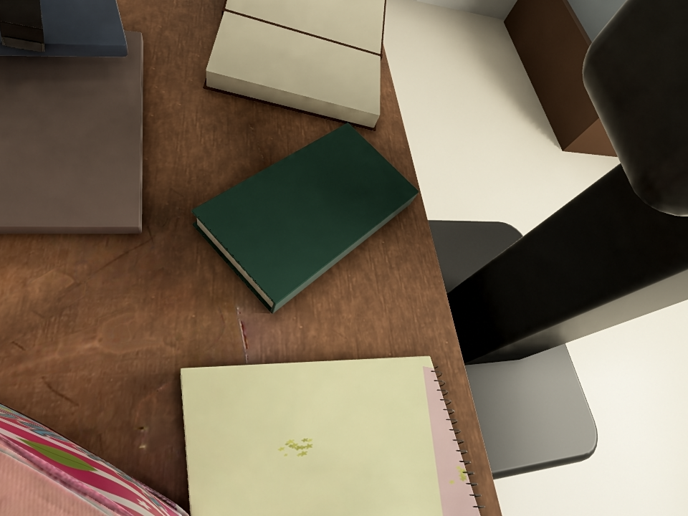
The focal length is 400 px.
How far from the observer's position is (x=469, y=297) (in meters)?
0.788

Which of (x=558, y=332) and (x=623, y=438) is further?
(x=623, y=438)

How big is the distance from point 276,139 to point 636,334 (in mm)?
1569

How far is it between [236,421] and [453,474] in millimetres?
166

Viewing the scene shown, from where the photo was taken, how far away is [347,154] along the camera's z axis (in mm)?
412

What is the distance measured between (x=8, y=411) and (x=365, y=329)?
24.5 cm

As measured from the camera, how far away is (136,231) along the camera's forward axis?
33.5 cm

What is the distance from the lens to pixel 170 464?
0.274 metres

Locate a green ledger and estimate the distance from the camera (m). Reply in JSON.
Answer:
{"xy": [299, 213], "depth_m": 0.364}

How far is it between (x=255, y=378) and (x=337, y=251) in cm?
12.7

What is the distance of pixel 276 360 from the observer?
12.78 inches

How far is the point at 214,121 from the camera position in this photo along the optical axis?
41.5 centimetres

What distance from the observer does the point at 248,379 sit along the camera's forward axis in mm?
295

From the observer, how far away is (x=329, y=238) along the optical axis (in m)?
0.361

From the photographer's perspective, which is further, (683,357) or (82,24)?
(683,357)

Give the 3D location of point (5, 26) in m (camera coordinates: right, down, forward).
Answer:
(-0.246, -0.168, 0.293)

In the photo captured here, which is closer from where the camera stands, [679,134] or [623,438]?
[679,134]

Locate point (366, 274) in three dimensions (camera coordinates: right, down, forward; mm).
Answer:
(21, 16, 383)
